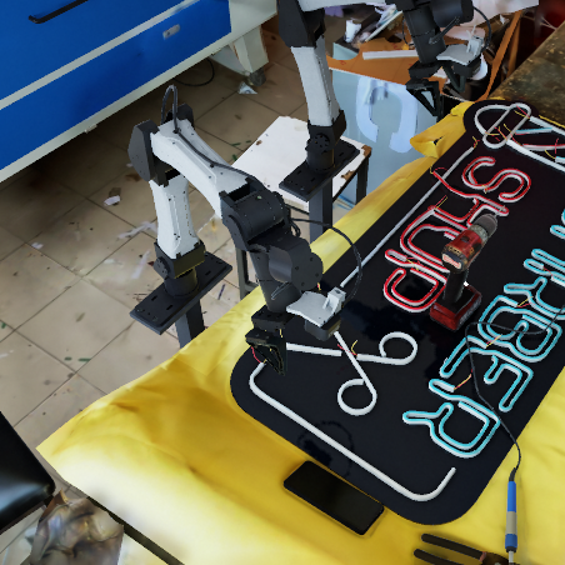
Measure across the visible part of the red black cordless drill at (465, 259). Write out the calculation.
Physical size ~ 22.3 cm
Edges: (448, 328), (475, 221)
Size in the image = sqrt((475 - 448)**2 + (328 - 221)**2) = 110 px
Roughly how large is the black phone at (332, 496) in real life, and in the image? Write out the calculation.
Physical size ~ 15.9 cm
Edges: (293, 472), (374, 522)
Size in the image = sqrt((374 - 293)**2 + (522 - 472)**2) = 95 px
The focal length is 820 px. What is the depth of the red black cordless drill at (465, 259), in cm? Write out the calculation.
Distance from the camera = focal length * physical size / size in the image = 820 * 22.3 / 110 = 166.2 cm
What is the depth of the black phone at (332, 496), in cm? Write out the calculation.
Distance from the camera = focal length * physical size / size in the image = 820 * 15.9 / 95 = 137.2 cm
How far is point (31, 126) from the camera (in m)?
2.677
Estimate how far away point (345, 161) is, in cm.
193.3
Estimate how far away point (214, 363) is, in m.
1.549
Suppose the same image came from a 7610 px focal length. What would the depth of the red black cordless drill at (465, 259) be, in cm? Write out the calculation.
Distance from the camera = focal length * physical size / size in the image = 7610 * 22.3 / 110 = 1542.8 cm
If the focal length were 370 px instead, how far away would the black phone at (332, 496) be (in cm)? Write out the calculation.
Distance from the camera = focal length * physical size / size in the image = 370 * 15.9 / 95 = 61.9 cm
